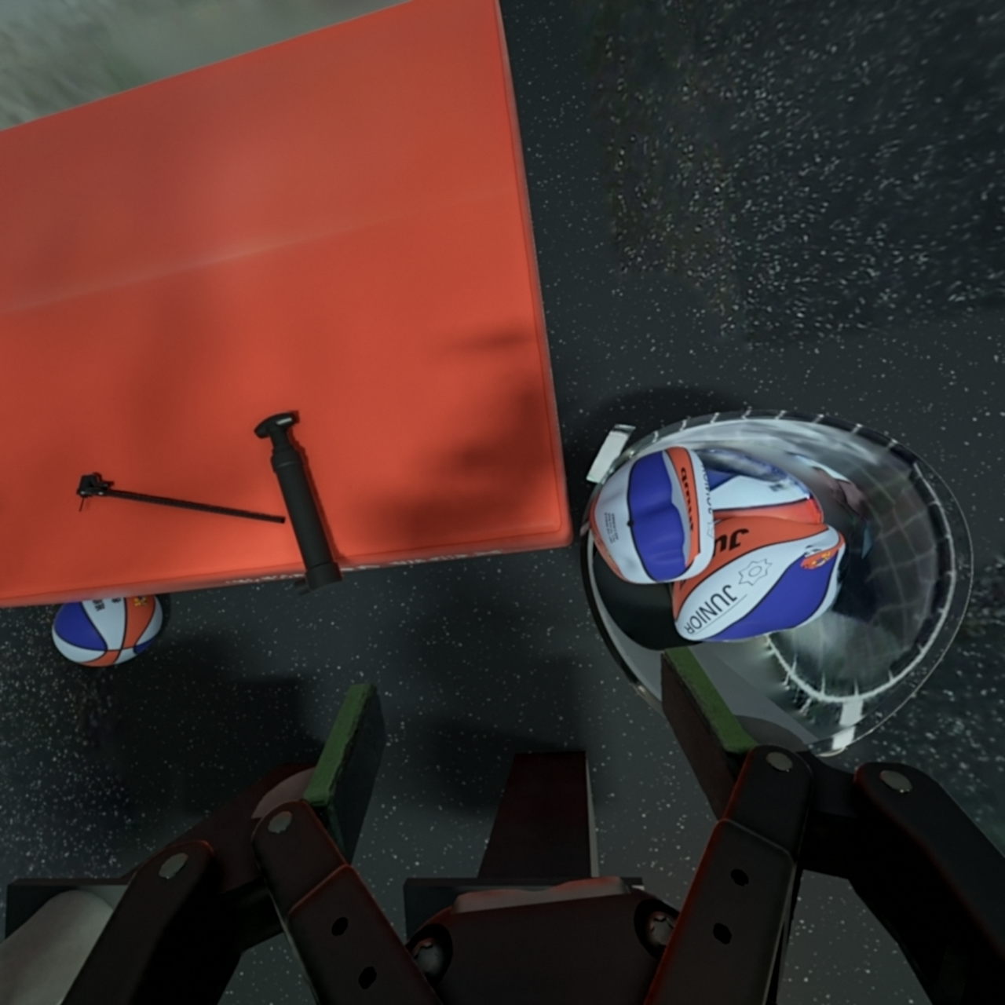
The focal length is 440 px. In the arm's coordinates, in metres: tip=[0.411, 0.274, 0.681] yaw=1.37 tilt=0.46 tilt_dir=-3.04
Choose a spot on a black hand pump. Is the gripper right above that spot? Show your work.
Black hand pump: at (308, 515)
Where the gripper would land: (567, 576)
Error right in the picture ≈ -0.262 m
Error up in the picture ≈ 0.117 m
Picture right, in the arm's axes = (cos(yaw), sin(yaw)) = (cos(1.37), sin(1.37)) = (0.199, 0.980)
Picture up, in the arm's axes = (-sin(yaw), cos(yaw)) = (-0.980, 0.199)
Move = error right * picture right + error up * picture up = -0.262 * (0.199, 0.980) + 0.117 * (-0.980, 0.199) = (-0.167, -0.233) m
Goal = tip + move = (0.411, 0.274) + (-0.167, -0.233) = (0.244, 0.041) m
Length of the move = sqrt((-0.167)^2 + (-0.233)^2) = 0.287 m
Lined up (within 0.02 m)? 0.287 >= 0.02, so no
